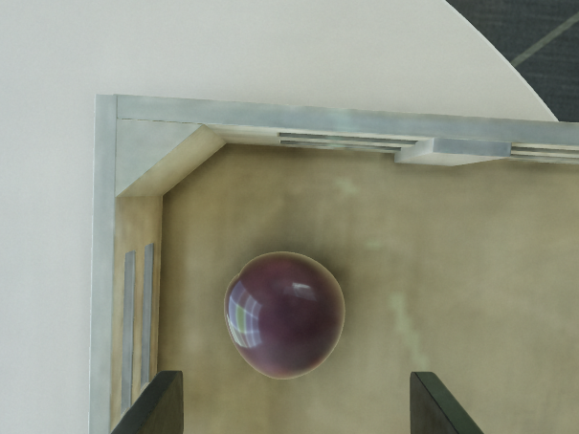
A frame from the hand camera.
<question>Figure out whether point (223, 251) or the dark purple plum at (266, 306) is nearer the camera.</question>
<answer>Looks like the dark purple plum at (266, 306).</answer>
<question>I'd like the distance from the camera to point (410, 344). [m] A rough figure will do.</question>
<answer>Point (410, 344) sits about 0.19 metres away.</answer>
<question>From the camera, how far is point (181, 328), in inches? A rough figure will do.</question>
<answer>Point (181, 328) sits about 8 inches away.</answer>
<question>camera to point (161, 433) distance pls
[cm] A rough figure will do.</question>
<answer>9 centimetres from the camera.</answer>
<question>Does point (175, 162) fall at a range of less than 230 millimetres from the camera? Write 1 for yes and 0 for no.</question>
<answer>1</answer>
